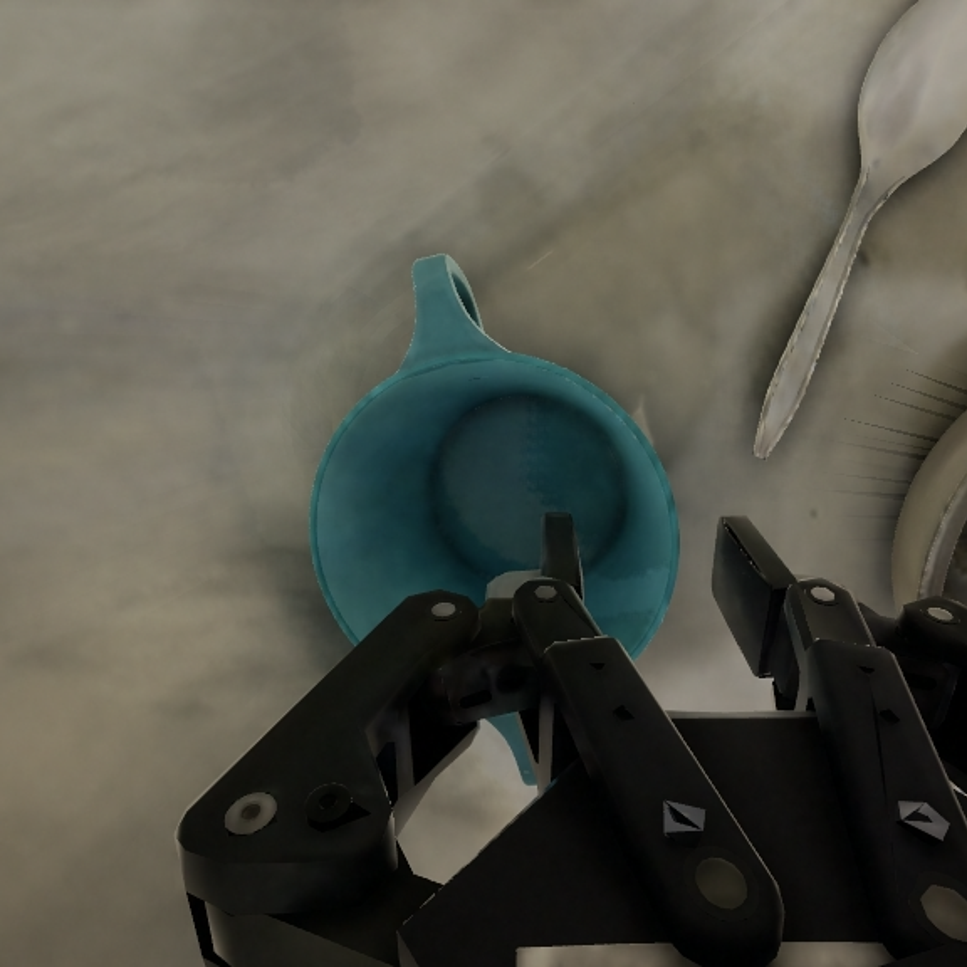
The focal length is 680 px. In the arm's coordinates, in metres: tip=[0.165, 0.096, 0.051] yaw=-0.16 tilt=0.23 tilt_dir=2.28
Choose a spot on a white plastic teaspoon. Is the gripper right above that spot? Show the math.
White plastic teaspoon: pixel (919, 69)
Where the gripper would land: (641, 510)
Error right in the image ≈ 0.070 m
Error up in the image ≈ 0.127 m
Image right, in the arm's axes = (cos(yaw), sin(yaw)) = (cos(-0.16), sin(-0.16)) = (0.987, -0.159)
Image up, in the arm's axes = (-sin(yaw), cos(yaw)) = (0.159, 0.987)
Move = error right * image right + error up * image up = 0.070 * (0.987, -0.159) + 0.127 * (0.159, 0.987) = (0.089, 0.114) m
Target = tip + move = (0.165, 0.096) + (0.089, 0.114) = (0.254, 0.210) m
Length of the move = sqrt(0.089^2 + 0.114^2) = 0.145 m
Lined up (within 0.02 m)? 0.145 >= 0.02, so no
